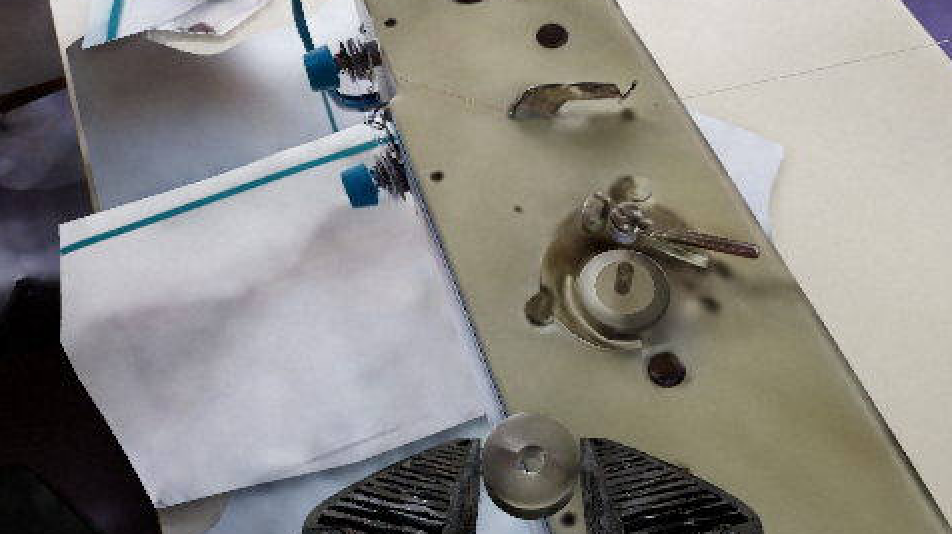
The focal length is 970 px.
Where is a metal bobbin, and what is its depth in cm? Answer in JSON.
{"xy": [503, 467], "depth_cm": 21.3}
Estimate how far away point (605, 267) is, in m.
0.297
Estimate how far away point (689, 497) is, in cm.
18.0
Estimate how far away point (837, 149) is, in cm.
60.0
